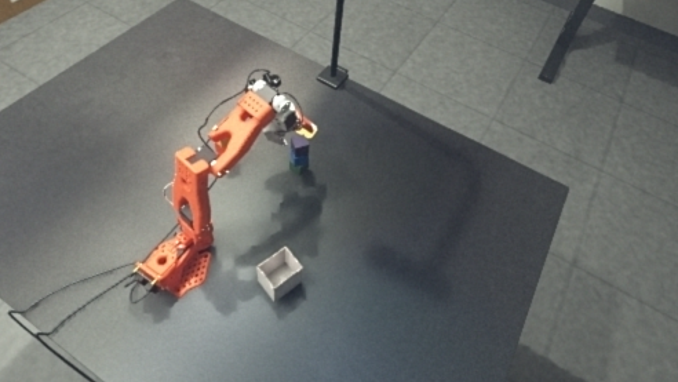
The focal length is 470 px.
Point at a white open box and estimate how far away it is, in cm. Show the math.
Pixel: (270, 275)
Edge pixels: (262, 286), (297, 260)
Span in the image = √((297 - 262)² + (286 - 260)²) = 44 px
True span ≈ 7.1 cm
Depth = focal length × true span / span in the image = 470 × 7.1 / 44 = 75.8 cm
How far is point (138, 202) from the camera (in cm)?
88.8
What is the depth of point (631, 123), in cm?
222.5
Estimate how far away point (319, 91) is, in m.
1.12
